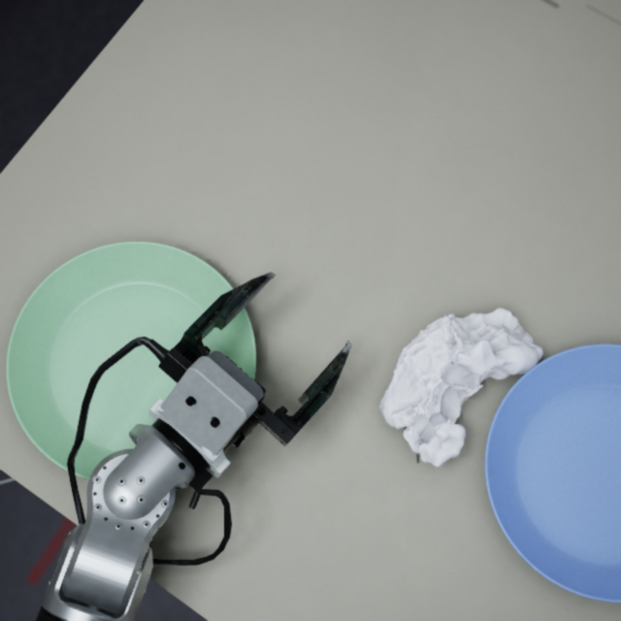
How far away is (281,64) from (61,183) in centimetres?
20.6

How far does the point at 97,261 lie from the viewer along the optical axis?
0.870 m

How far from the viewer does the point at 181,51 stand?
0.939m

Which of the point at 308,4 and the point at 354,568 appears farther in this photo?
the point at 308,4

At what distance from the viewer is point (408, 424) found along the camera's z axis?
823 mm

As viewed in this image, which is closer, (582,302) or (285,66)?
(582,302)

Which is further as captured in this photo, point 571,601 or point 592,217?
point 592,217

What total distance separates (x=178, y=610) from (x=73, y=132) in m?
0.863

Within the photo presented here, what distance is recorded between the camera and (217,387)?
0.671m

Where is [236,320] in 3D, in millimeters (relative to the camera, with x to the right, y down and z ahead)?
(-57, 8, 858)

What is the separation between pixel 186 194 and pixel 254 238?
2.62 inches

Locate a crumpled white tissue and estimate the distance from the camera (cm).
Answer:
(502, 351), 83.0 cm

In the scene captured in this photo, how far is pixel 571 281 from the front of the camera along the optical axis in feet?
2.894

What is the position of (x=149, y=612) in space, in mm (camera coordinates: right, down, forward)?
(-225, 423, 1573)

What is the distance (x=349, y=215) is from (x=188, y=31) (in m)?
0.212

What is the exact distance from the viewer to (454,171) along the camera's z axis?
90.8cm

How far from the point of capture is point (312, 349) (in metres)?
0.870

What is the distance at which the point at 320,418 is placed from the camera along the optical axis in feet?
2.807
